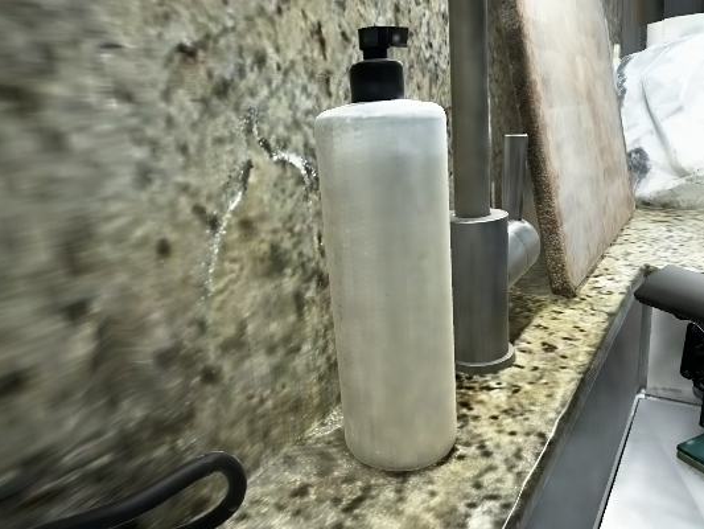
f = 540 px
The distance between the camera and the tap lever handle near (514, 167) comes out to 41.5 cm.
The distance between the camera and the wooden cutting board near (558, 69) comes out to 50.2 cm.
Measured from the camera, the surface at (608, 445) is 43.5 cm away.
The camera sees the black power cord near (126, 508) at a depth of 14.6 cm.
The camera's distance to the surface at (571, 429) is greater than its distance to the white soap bottle near (400, 167) by 8.3 cm.
